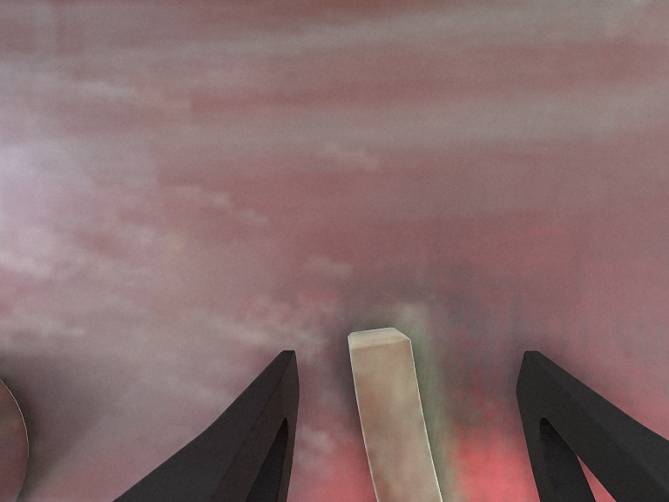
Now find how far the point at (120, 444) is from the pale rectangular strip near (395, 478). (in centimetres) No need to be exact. I'd say 9 cm.
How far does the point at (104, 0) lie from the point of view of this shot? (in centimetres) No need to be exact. The depth is 13 cm.
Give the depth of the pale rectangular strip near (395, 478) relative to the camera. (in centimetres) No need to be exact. Close to 10 cm.
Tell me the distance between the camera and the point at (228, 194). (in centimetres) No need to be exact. It's roughly 13 cm from the lens.
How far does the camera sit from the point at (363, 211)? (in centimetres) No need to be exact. Roughly 12 cm from the viewpoint.
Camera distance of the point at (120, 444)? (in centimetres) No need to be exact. That's 14 cm.
